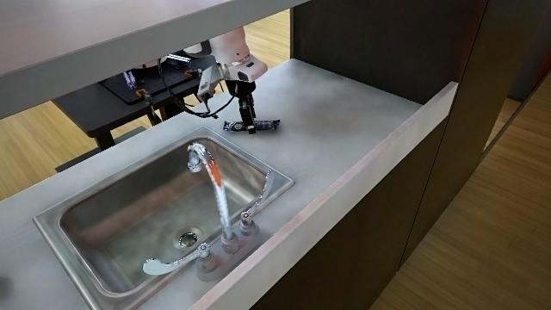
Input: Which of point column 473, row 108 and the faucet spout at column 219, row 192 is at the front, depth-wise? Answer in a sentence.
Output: Measured from the camera, the closer of point column 473, row 108 and the faucet spout at column 219, row 192 is the faucet spout at column 219, row 192.
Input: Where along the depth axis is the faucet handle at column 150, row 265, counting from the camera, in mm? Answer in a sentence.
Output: The faucet handle at column 150, row 265 appears at a camera distance of 566 mm.
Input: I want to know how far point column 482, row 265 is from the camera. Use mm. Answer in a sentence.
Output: Point column 482, row 265 appears at a camera distance of 1613 mm.
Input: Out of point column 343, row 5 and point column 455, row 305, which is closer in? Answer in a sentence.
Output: Of point column 343, row 5 and point column 455, row 305, the lower depth value goes to point column 343, row 5.
